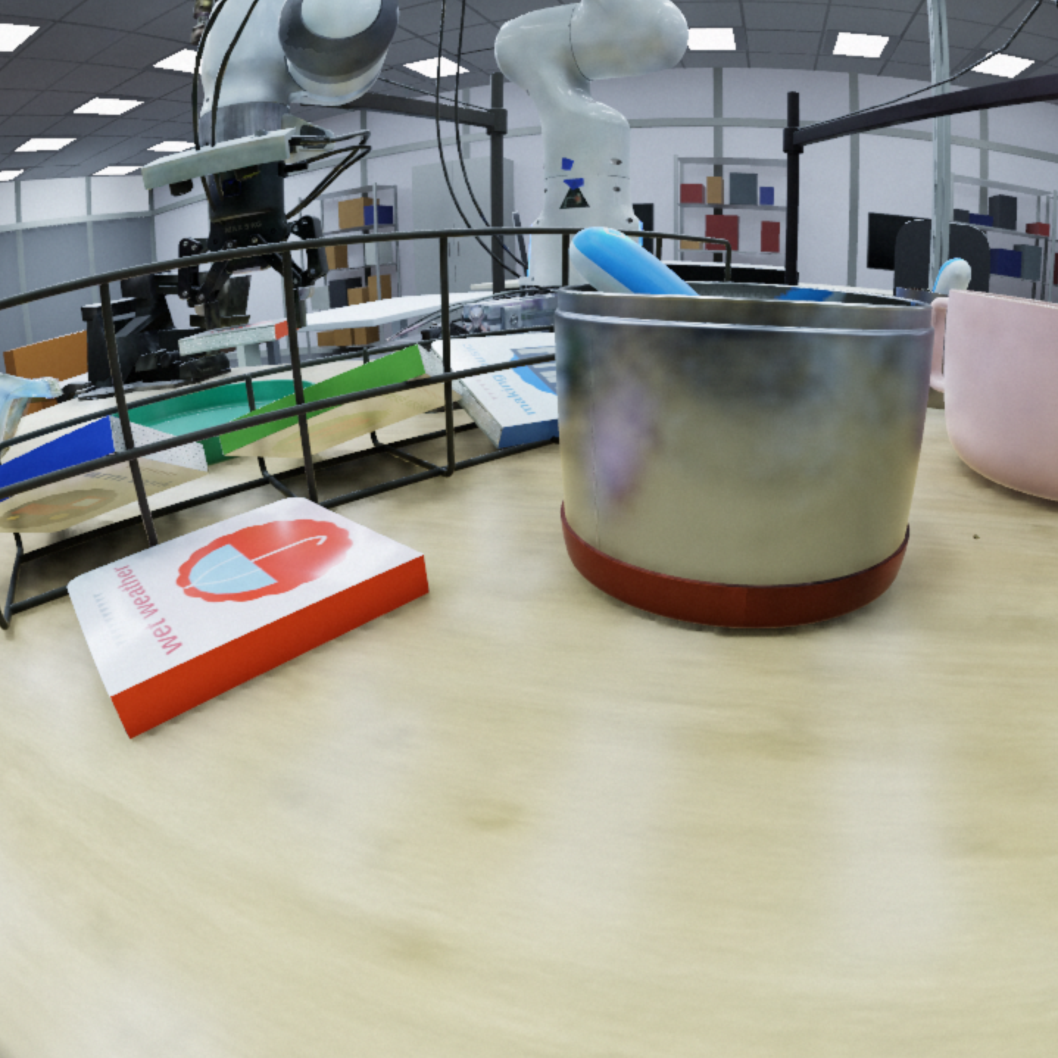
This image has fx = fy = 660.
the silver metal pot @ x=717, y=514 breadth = 10.1 cm
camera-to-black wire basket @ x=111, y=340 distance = 15.9 cm
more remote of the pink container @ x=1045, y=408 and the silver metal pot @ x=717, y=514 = The pink container
